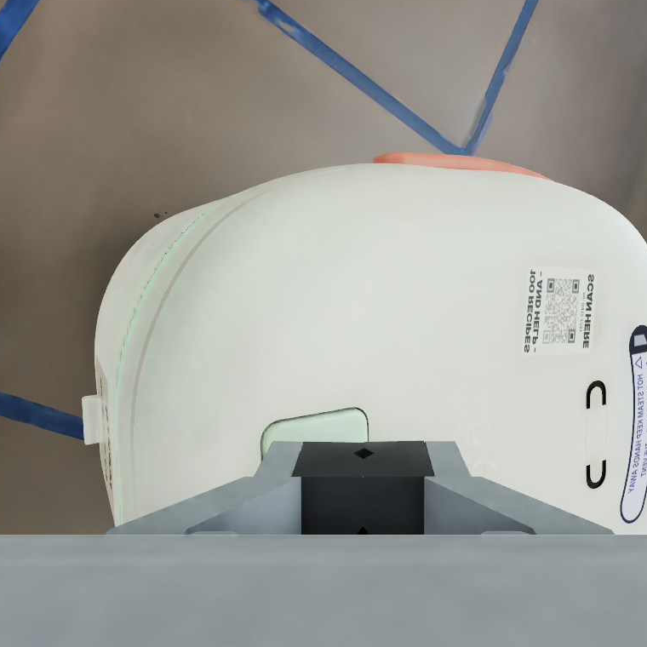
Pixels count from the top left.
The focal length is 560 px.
* **left/right shift for the spot at (304, 301):** Left: 14 millimeters
* **the spot at (403, 402) lateral offset from jaws:** Right: 9 millimeters
* **depth at the spot at (403, 402):** 137 millimeters
* **Euclidean distance to the spot at (516, 108) from fingertips:** 359 millimeters
* **the spot at (304, 301) depth from viewpoint:** 125 millimeters
